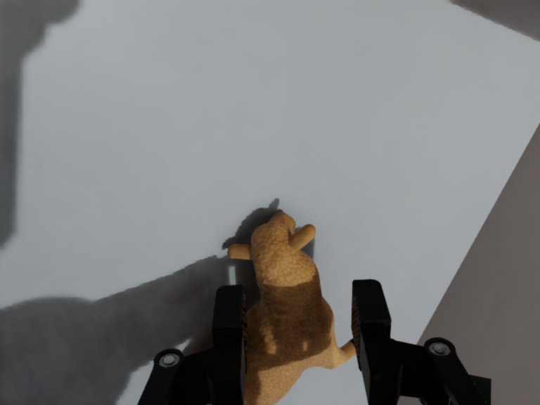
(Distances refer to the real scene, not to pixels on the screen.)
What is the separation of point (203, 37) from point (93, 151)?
4.0 cm

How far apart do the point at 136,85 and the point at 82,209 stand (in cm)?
3.6

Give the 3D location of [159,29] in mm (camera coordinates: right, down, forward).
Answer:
(-26, -41, 139)

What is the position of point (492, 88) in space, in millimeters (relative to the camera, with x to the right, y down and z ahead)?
(85, -43, 221)

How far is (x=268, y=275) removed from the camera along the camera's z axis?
171mm

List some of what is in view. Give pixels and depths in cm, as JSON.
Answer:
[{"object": "tan animal toy", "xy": [285, 285], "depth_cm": 17.1}]

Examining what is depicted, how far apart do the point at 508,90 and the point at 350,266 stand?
93 mm

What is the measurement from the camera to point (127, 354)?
18.7cm

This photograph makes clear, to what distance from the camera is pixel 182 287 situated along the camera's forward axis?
18.5 cm

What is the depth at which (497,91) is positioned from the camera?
0.22 m

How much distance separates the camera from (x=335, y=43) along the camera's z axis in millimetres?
169

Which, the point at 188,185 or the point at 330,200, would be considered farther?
the point at 330,200

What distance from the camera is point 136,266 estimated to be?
171 mm

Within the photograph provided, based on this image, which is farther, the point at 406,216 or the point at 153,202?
the point at 406,216

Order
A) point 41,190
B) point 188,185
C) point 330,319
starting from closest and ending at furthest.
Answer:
point 41,190 < point 188,185 < point 330,319

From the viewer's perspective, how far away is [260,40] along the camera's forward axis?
155mm

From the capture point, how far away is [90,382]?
0.605ft

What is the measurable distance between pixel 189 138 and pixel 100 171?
0.03 metres
